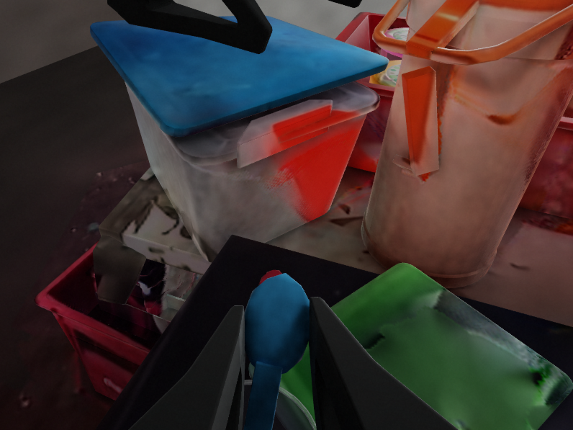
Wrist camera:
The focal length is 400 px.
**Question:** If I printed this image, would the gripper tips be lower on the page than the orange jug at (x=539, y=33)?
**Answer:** Yes

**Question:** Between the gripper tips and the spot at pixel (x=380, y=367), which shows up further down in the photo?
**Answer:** The spot at pixel (x=380, y=367)

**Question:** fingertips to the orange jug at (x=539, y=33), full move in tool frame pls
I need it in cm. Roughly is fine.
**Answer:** Right by 15 cm, up by 6 cm and forward by 15 cm

